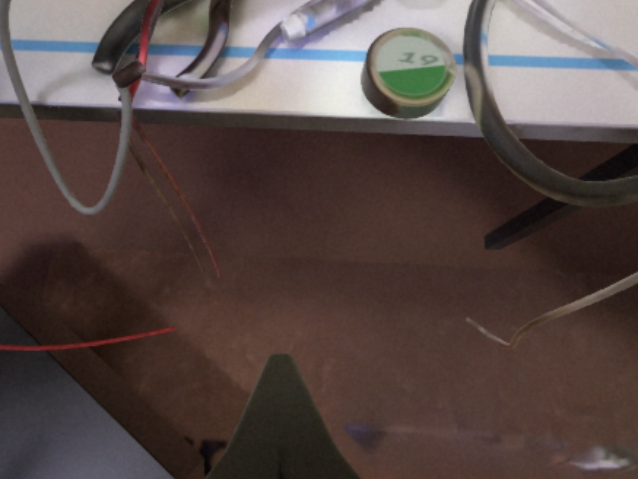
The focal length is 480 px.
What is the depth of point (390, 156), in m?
1.133
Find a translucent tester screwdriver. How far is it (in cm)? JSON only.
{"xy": [320, 18], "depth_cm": 28.9}
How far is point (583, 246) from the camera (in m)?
1.054
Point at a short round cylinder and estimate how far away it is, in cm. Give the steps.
Position in the image: (403, 78)
Endpoints: (394, 116), (423, 29)
Span in the image = √((423 − 394)² + (116 − 29)²) = 92 px
Physical span ≈ 5.3 cm
Distance from the camera = focal length × physical span ÷ span in the image = 480 × 5.3 ÷ 92 = 27.7 cm
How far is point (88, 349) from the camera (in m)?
0.946
